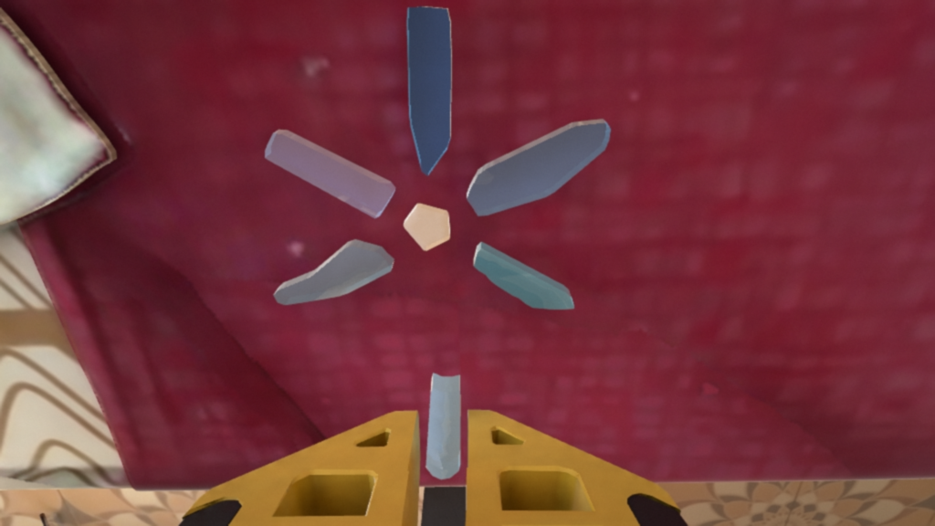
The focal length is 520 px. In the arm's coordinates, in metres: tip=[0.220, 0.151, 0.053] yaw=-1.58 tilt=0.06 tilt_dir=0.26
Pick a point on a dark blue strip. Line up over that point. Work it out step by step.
Dark blue strip: pixel (432, 82)
Spot straight below the gripper: (450, 312)
Error right in the image ≈ -0.004 m
Error up in the image ≈ 0.055 m
Image right, in the arm's axes = (cos(yaw), sin(yaw)) = (cos(-1.58), sin(-1.58)) = (-0.009, -1.000)
Image up, in the arm's axes = (-sin(yaw), cos(yaw)) = (1.000, -0.009)
Move = error right · image right + error up · image up = -0.004 · (-0.009, -1.000) + 0.055 · (1.000, -0.009) = (0.055, 0.004) m
New position = tip + move = (0.220, 0.151) + (0.055, 0.004) = (0.275, 0.155) m
Length of the move = √(0.055² + 0.004²) = 0.055 m
Already lined up (within 0.02 m)? 0.055 ≥ 0.02, so no
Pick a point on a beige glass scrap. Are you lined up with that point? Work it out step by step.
Beige glass scrap: pixel (424, 222)
Spot straight below the gripper: (450, 312)
Error right in the image ≈ -0.005 m
Error up in the image ≈ 0.026 m
Image right, in the arm's axes = (cos(yaw), sin(yaw)) = (cos(-1.58), sin(-1.58)) = (-0.009, -1.000)
Image up, in the arm's axes = (-sin(yaw), cos(yaw)) = (1.000, -0.009)
Move = error right · image right + error up · image up = -0.005 · (-0.009, -1.000) + 0.026 · (1.000, -0.009) = (0.026, 0.005) m
New position = tip + move = (0.220, 0.151) + (0.026, 0.005) = (0.246, 0.156) m
Length of the move = √(0.026² + 0.005²) = 0.026 m
Lined up (within 0.02 m)? 0.026 ≥ 0.02, so no
